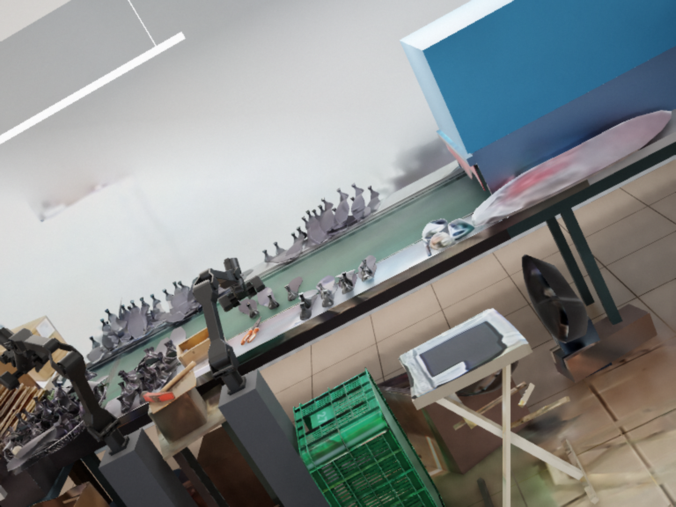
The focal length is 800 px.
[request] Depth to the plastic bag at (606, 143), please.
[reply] roughly 2.74 meters
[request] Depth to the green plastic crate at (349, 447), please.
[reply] roughly 2.52 meters
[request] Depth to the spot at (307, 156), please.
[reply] roughly 4.48 meters
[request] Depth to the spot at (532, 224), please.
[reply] roughly 3.02 meters
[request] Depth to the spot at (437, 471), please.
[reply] roughly 3.15 meters
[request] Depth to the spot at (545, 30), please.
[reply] roughly 2.80 meters
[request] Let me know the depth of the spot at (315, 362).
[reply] roughly 4.60 meters
